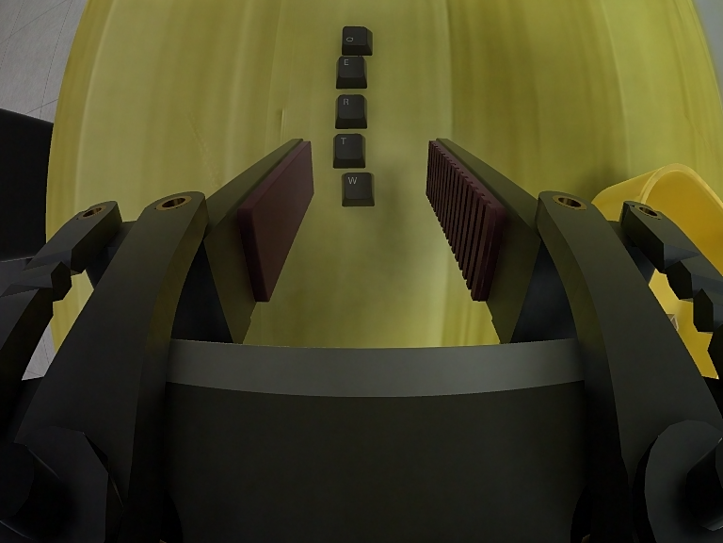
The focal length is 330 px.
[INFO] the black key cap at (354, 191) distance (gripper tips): 4.9 cm
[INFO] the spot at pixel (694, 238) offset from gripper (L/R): right 24.9 cm
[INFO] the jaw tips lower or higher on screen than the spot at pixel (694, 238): higher
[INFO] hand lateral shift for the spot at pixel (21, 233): left 35.6 cm
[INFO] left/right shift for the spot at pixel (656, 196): right 18.9 cm
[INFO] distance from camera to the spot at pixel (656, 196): 15.4 cm
